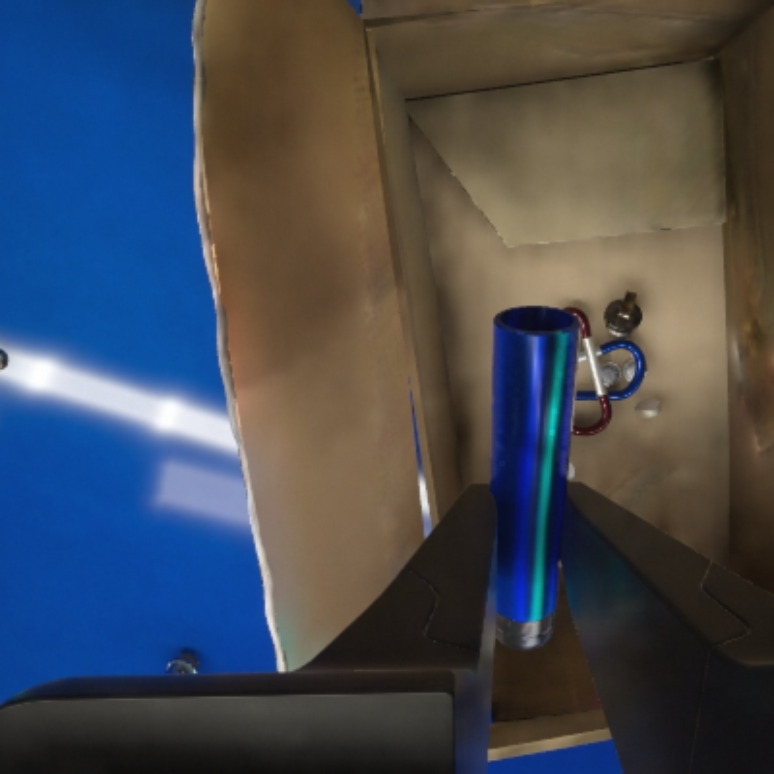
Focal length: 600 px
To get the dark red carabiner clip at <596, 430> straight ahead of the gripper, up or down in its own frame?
Down.

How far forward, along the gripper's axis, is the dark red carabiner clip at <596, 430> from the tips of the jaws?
About 0.097m.

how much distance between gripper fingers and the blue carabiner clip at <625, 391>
About 0.114m.

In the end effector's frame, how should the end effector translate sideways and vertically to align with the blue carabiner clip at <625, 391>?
Right by 0.051m, then down by 0.014m.

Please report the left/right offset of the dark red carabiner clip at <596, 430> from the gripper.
Right by 0.041m.

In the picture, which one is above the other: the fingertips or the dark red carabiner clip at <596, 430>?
The dark red carabiner clip at <596, 430>.

